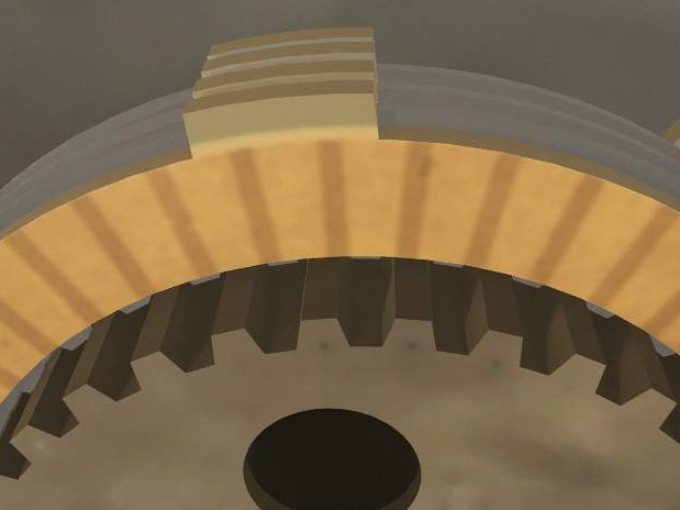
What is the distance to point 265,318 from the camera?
8.4 cm

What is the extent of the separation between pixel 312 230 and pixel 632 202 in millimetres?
27

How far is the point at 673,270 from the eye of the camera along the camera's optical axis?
0.273 feet

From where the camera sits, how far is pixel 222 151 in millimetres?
79

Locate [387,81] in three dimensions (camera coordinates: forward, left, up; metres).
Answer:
(0.088, -0.004, 0.016)

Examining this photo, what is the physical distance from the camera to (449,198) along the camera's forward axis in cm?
8.0

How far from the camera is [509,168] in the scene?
7.9 centimetres

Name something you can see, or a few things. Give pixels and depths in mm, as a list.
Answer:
- grey steel plate (601, 153): 81 mm

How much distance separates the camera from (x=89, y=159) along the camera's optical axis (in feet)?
0.28

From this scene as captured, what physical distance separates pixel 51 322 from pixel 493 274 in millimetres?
41

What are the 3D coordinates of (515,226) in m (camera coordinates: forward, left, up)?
(0.081, -0.015, 0.002)

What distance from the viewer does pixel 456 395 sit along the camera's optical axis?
0.08 m

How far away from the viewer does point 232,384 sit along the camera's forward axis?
0.08m

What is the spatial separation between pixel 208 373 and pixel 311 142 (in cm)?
2.2
